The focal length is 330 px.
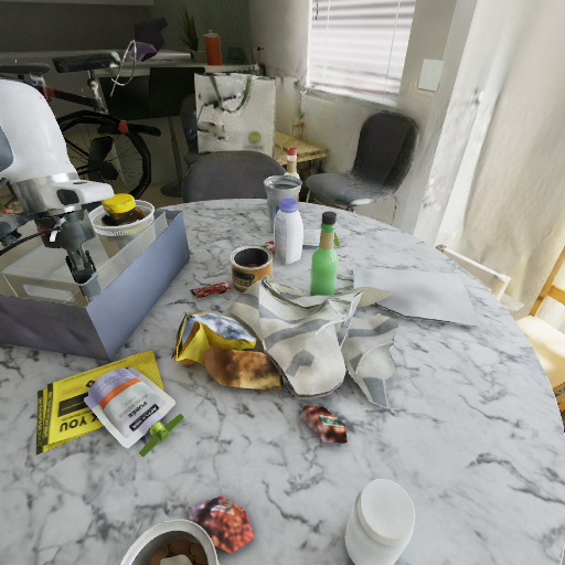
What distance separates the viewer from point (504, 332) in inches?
22.97

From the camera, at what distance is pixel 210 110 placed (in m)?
2.00

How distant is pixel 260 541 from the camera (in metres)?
0.35

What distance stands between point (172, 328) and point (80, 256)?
0.607ft

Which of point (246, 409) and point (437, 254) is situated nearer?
point (246, 409)

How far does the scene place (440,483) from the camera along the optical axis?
15.34 inches

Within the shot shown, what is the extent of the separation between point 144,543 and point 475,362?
0.50 m

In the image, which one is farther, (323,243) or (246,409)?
(323,243)

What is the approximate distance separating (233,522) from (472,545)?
0.813 feet

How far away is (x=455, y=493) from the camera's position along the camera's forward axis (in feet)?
1.25

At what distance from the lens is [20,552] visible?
33.8cm

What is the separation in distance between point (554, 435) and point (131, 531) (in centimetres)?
52.5

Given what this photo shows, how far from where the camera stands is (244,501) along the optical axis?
1.228 feet

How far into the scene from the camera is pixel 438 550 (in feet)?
1.12

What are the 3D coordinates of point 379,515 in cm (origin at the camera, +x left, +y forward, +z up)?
(-8.1, 28.2, -19.7)

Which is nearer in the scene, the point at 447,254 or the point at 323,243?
the point at 323,243

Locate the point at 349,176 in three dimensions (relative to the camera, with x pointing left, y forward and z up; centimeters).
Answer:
(-40.2, 201.5, 64.2)
